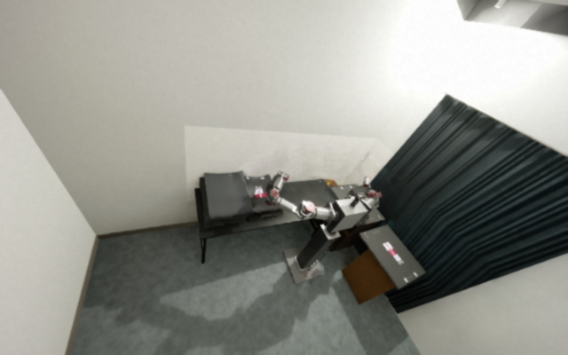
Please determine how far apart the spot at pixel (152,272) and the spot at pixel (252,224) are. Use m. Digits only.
1.17
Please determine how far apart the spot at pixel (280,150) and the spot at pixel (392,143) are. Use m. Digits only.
1.40
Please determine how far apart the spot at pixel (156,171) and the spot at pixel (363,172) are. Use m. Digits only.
2.50
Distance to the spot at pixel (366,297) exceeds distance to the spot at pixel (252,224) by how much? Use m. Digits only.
0.40
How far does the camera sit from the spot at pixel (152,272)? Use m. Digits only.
1.97
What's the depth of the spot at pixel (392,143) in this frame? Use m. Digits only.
2.36
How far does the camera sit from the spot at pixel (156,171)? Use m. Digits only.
1.71
